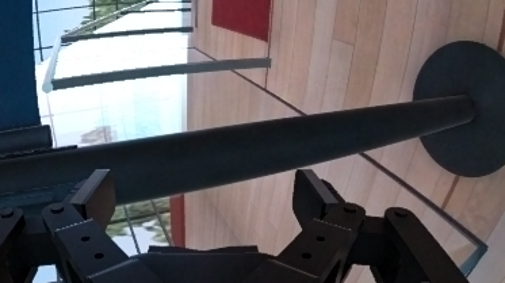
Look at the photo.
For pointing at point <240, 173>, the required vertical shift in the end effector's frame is down.
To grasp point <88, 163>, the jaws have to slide left.
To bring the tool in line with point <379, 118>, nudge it right.
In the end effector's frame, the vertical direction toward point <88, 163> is down.
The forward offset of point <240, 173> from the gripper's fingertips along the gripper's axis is 15.6 centimetres.
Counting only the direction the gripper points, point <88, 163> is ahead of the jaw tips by 10.8 centimetres.
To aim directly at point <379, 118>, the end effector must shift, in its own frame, down.
